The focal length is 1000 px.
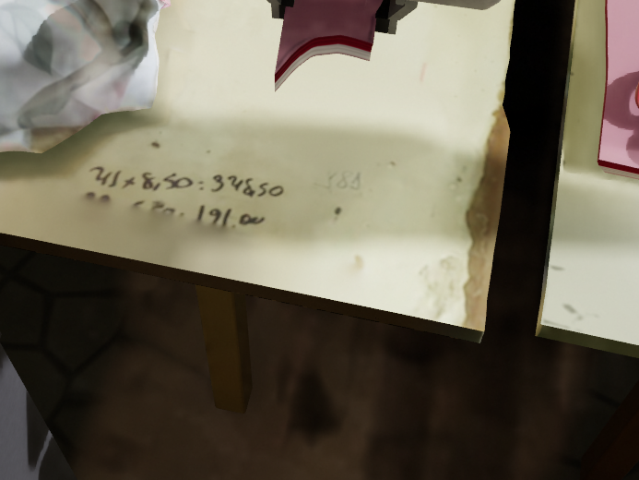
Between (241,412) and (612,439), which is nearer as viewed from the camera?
(612,439)

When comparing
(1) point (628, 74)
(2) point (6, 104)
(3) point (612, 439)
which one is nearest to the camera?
(2) point (6, 104)

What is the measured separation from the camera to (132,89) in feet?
2.465

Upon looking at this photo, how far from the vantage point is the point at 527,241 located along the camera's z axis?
1.768m

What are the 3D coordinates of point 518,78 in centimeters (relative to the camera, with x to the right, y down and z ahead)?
(39.4, -31.8, 196.4)

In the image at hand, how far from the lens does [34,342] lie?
1.642m

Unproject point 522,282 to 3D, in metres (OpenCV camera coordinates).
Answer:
(0.351, 0.074, 1.723)

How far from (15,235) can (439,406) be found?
101.8cm

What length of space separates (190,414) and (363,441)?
277 mm

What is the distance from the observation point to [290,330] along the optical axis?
166.5cm

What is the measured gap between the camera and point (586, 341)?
2.241ft

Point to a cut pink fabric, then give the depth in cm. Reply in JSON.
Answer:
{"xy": [328, 23], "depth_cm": 63.1}

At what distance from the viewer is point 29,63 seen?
742 mm

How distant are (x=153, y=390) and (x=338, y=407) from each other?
0.977 feet

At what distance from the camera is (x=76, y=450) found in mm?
1549

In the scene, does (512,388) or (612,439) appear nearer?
(612,439)

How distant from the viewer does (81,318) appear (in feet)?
5.465

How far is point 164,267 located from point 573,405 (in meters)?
1.077
